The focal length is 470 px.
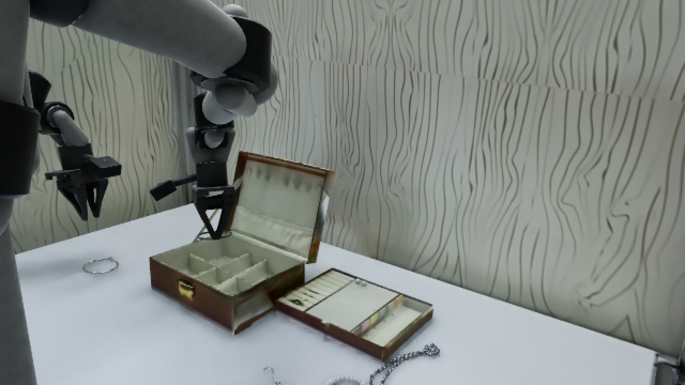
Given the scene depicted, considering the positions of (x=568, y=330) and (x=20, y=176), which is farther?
(x=568, y=330)

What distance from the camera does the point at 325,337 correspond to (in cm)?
74.7

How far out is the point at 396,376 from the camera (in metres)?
0.66

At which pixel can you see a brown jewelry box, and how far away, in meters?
(252, 262), 0.948 meters

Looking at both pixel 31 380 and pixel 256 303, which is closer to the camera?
pixel 31 380

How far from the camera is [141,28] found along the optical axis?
0.39m

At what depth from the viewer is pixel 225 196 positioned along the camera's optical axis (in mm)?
855

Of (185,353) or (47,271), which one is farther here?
(47,271)

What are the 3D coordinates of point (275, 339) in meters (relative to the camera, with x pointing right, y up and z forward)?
(-0.104, -0.229, 0.737)

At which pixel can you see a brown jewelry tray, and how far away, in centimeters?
[334,292], 83.3 centimeters

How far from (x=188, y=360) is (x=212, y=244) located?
0.33 m

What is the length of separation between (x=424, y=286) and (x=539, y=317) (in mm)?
212

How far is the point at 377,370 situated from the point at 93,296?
52.3cm

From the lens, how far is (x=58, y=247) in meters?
1.03

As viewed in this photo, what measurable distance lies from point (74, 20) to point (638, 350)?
2.815ft

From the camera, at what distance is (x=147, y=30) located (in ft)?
1.28

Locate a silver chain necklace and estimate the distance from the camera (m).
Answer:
(430, 350), 0.715 m

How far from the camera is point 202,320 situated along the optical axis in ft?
2.56

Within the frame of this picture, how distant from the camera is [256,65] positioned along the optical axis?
505 millimetres

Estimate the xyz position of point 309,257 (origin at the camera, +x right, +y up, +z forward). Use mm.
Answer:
(-59, -118, 865)
